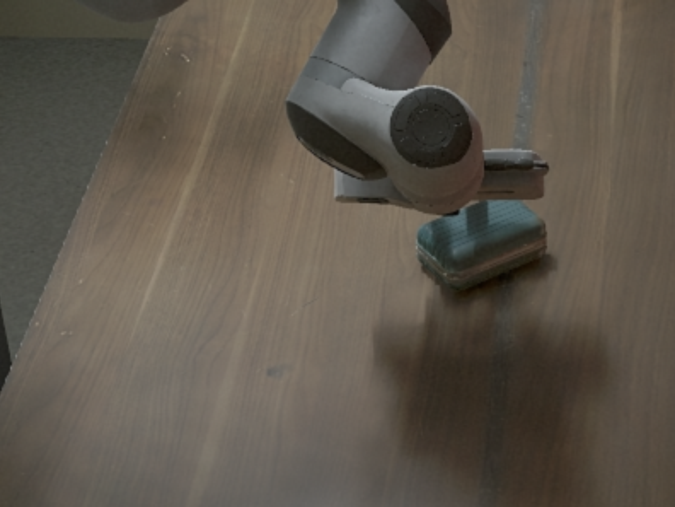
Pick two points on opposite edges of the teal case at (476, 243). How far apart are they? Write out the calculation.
Physical size ≈ 12.6 cm
Edges: (424, 264), (540, 218)
Size in the image = √((540 - 424)² + (264 - 218)²) = 125 px
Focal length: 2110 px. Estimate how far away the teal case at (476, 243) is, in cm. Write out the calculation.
Distance = focal length · physical size / size in the image = 2110 · 12.6 / 125 = 212.7 cm
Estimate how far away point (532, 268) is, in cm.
214.8
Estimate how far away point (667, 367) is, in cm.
200.8
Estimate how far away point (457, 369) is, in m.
2.026
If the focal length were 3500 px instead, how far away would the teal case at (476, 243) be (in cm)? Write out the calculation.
Distance = focal length · physical size / size in the image = 3500 · 12.6 / 125 = 352.8 cm
